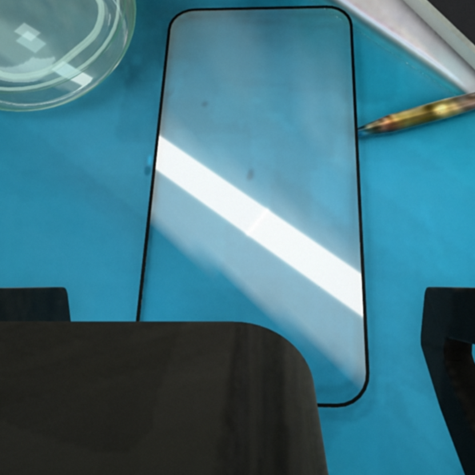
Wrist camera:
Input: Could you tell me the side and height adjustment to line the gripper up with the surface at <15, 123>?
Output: left: 3.4 inches, then up: 1.5 inches
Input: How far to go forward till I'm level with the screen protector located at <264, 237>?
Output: roughly 2.1 inches
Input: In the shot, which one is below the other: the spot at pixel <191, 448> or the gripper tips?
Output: the spot at pixel <191, 448>
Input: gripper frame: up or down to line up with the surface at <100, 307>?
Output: down
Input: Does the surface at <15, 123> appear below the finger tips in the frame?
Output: no
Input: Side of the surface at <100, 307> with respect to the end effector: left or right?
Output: left
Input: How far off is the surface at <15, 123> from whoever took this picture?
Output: roughly 7.3 inches
